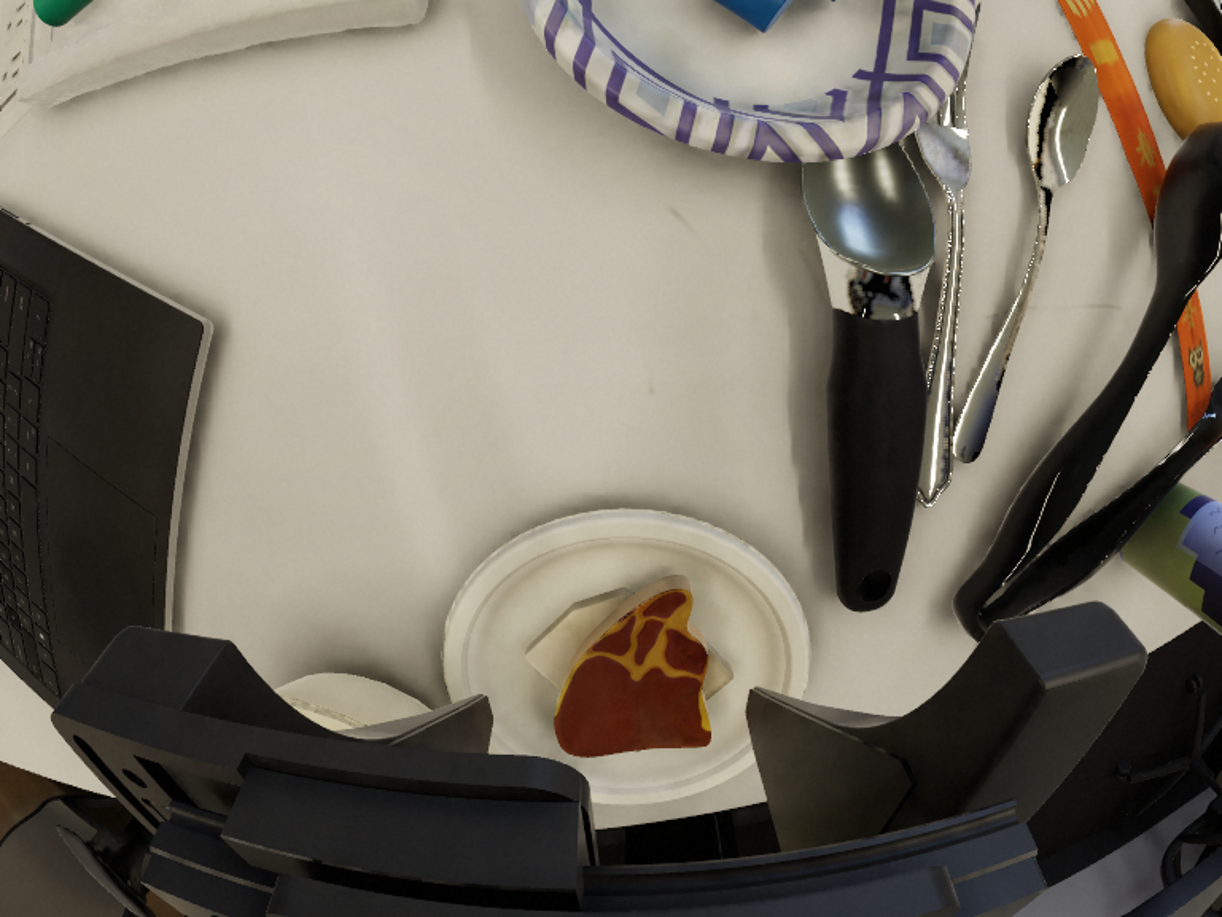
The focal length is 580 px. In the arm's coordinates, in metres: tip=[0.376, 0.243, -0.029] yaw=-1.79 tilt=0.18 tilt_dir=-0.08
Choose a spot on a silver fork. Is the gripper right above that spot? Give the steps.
Silver fork: pixel (937, 472)
Where the gripper would land: (621, 598)
Error right in the picture ≈ 0.124 m
Error up in the picture ≈ 0.044 m
Picture right, in the arm's axes = (cos(yaw), sin(yaw)) = (cos(-1.79), sin(-1.79)) = (-0.217, -0.976)
Picture up, in the arm's axes = (-sin(yaw), cos(yaw)) = (0.976, -0.217)
Move = error right × picture right + error up × picture up = 0.124 × (-0.217, -0.976) + 0.044 × (0.976, -0.217) = (0.016, -0.131) m
Target = tip + move = (0.376, 0.243) + (0.016, -0.131) = (0.392, 0.112) m
Distance to move = √(0.016² + (-0.131)²) = 0.132 m
Lined up (within 0.02 m)? 0.132 ≥ 0.02, so no
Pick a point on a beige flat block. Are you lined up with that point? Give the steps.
Beige flat block: pixel (548, 655)
Where the gripper would land: (621, 598)
Error right in the picture ≈ -0.029 m
Error up in the picture ≈ -0.027 m
Picture right, in the arm's axes = (cos(yaw), sin(yaw)) = (cos(-1.79), sin(-1.79)) = (-0.217, -0.976)
Picture up, in the arm's axes = (-sin(yaw), cos(yaw)) = (0.976, -0.217)
Move = error right × picture right + error up × picture up = -0.029 × (-0.217, -0.976) + (-0.027) × (0.976, -0.217) = (-0.020, 0.034) m
Target = tip + move = (0.376, 0.243) + (-0.020, 0.034) = (0.356, 0.277) m
Distance to move = √((-0.020)² + 0.034²) = 0.039 m
Lined up (within 0.02 m)? 0.039 ≥ 0.02, so no
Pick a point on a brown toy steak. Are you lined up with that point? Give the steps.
Brown toy steak: pixel (613, 701)
Where the gripper would land: (621, 598)
Error right in the picture ≈ -0.003 m
Error up in the picture ≈ -0.042 m
Picture right, in the arm's axes = (cos(yaw), sin(yaw)) = (cos(-1.79), sin(-1.79)) = (-0.217, -0.976)
Picture up, in the arm's axes = (-sin(yaw), cos(yaw)) = (0.976, -0.217)
Move = error right × picture right + error up × picture up = -0.003 × (-0.217, -0.976) + (-0.042) × (0.976, -0.217) = (-0.040, 0.012) m
Target = tip + move = (0.376, 0.243) + (-0.040, 0.012) = (0.336, 0.255) m
Distance to move = √((-0.040)² + 0.012²) = 0.042 m
Lined up (within 0.02 m)? 0.042 ≥ 0.02, so no
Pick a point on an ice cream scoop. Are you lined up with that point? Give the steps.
Ice cream scoop: pixel (887, 403)
Where the gripper would land: (621, 598)
Error right in the picture ≈ 0.087 m
Error up in the picture ≈ 0.077 m
Picture right, in the arm's axes = (cos(yaw), sin(yaw)) = (cos(-1.79), sin(-1.79)) = (-0.217, -0.976)
Picture up, in the arm's axes = (-sin(yaw), cos(yaw)) = (0.976, -0.217)
Move = error right × picture right + error up × picture up = 0.087 × (-0.217, -0.976) + 0.077 × (0.976, -0.217) = (0.056, -0.102) m
Target = tip + move = (0.376, 0.243) + (0.056, -0.102) = (0.432, 0.141) m
Distance to move = √(0.056² + (-0.102)²) = 0.116 m
Lined up (within 0.02 m)? 0.116 ≥ 0.02, so no
